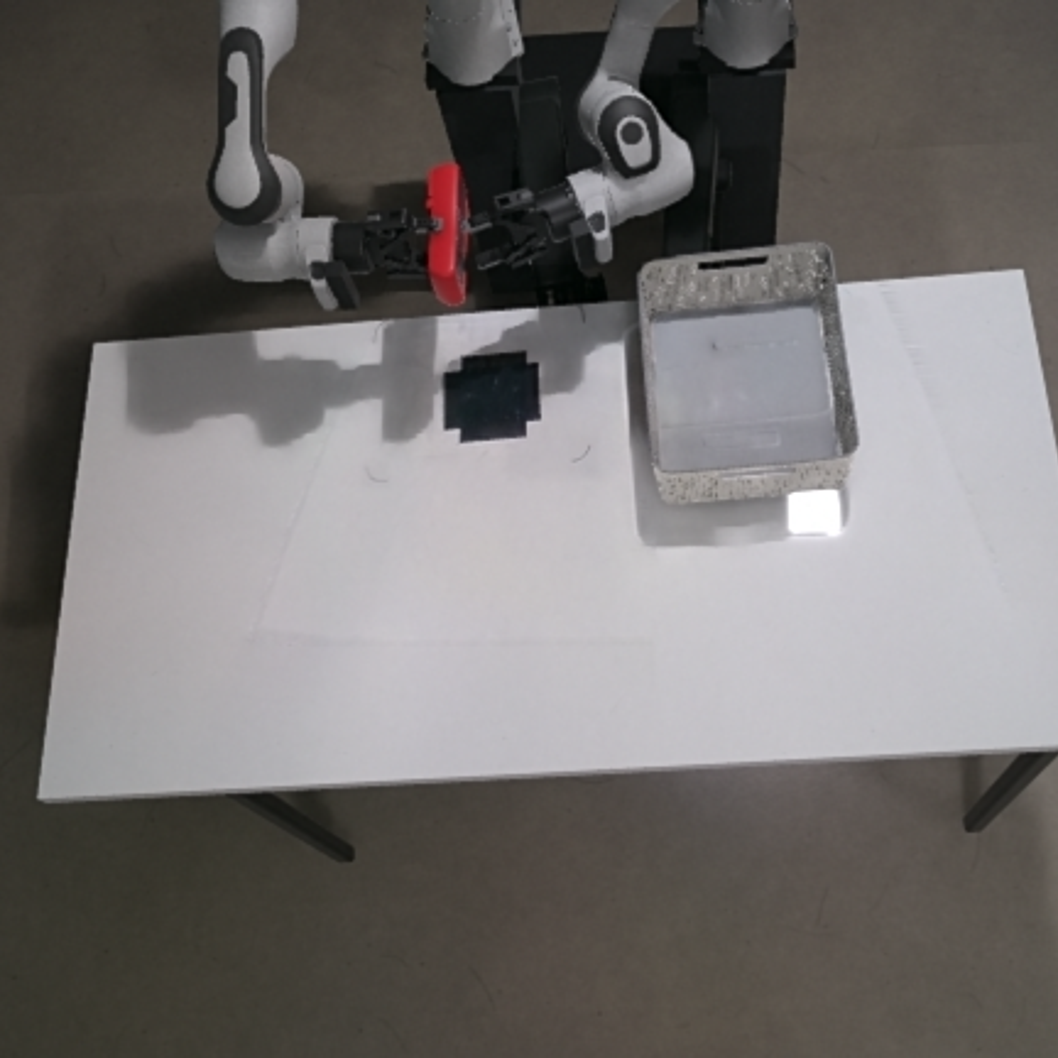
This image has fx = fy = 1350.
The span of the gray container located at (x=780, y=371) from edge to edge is 0.30 m.
